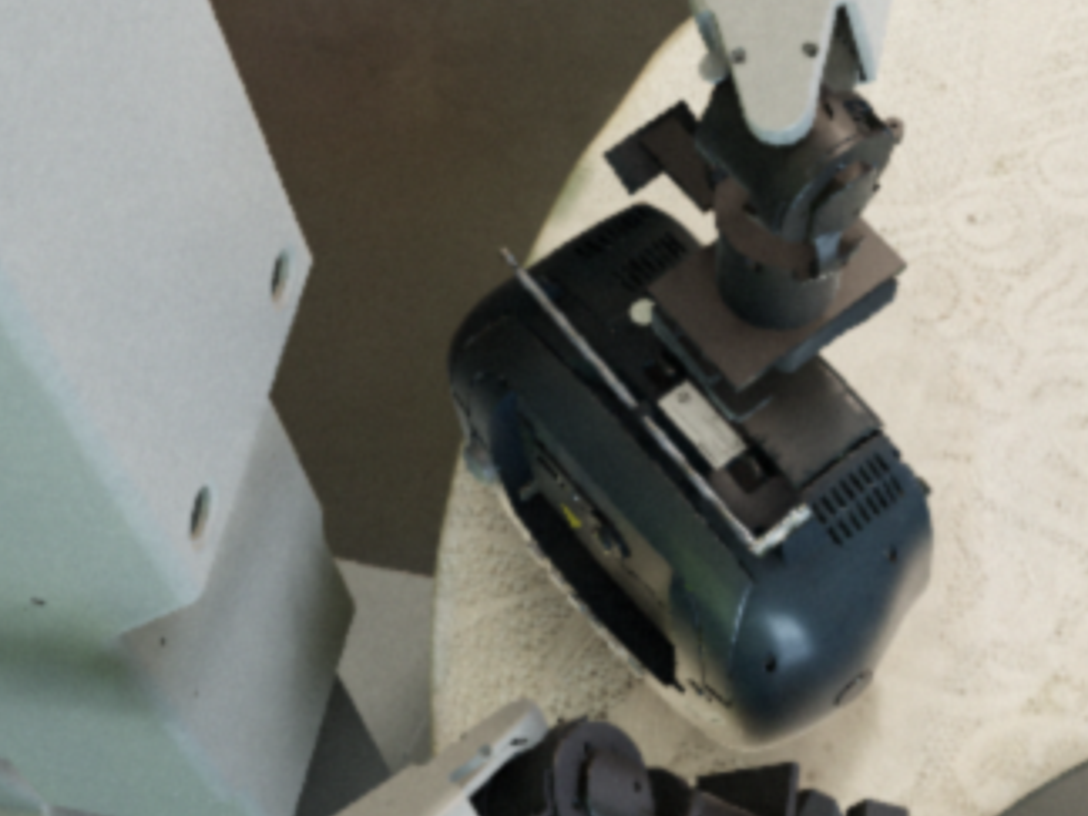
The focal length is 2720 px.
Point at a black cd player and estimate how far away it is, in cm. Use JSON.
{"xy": [552, 404], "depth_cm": 135.2}
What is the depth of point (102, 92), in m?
1.005
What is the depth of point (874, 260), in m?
1.256
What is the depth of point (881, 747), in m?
1.456
